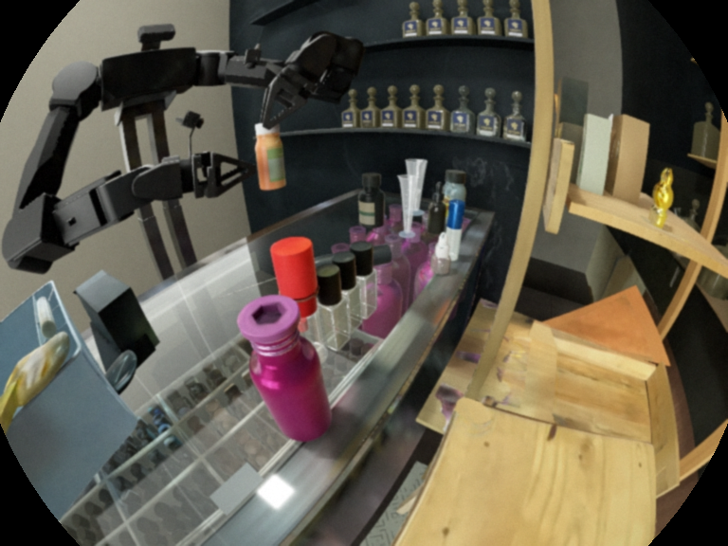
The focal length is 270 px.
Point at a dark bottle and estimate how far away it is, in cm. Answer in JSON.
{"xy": [375, 211], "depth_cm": 52.0}
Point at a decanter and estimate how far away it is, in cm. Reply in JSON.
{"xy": [390, 118], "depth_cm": 91.5}
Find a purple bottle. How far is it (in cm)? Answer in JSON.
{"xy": [293, 359], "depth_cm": 14.7}
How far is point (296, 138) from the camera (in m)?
1.34
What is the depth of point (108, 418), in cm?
13.4
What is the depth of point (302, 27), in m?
0.97
